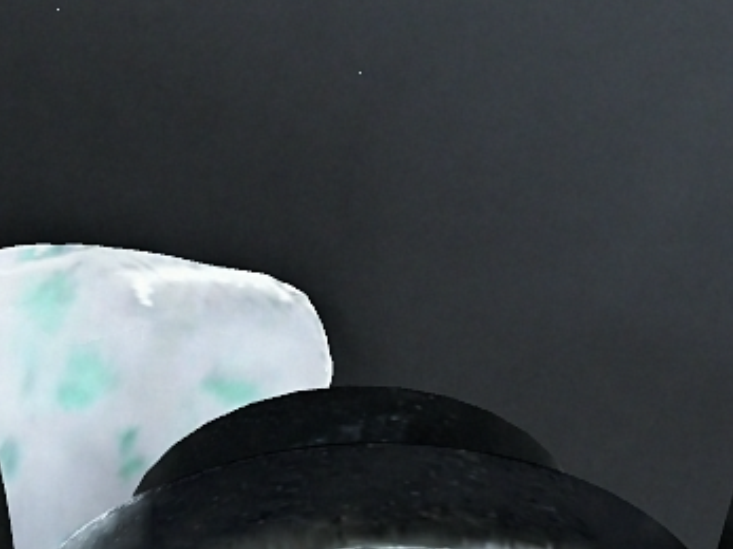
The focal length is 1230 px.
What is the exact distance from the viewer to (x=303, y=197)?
0.22 meters

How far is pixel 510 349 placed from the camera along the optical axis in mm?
240

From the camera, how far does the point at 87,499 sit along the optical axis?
19.6 cm

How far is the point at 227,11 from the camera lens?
195 millimetres

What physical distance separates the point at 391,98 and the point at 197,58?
0.03 m

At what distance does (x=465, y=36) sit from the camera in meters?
0.20

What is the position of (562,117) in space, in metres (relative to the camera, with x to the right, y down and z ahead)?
(0.033, -0.027, 0.211)

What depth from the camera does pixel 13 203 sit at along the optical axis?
213 millimetres

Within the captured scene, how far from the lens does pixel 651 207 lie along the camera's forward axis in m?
0.22

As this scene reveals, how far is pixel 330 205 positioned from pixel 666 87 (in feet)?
0.20

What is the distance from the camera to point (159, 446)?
20.3cm

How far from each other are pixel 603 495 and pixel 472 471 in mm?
15

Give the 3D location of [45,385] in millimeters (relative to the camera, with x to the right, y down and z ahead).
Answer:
(-52, 18, 195)

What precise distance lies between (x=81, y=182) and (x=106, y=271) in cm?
1.6

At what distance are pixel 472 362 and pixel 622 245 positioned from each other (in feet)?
0.12

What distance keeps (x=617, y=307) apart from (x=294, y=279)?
61 millimetres

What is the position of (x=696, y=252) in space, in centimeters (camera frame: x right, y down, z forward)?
(6.0, -0.4, 23.0)

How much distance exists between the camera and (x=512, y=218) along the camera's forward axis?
222mm
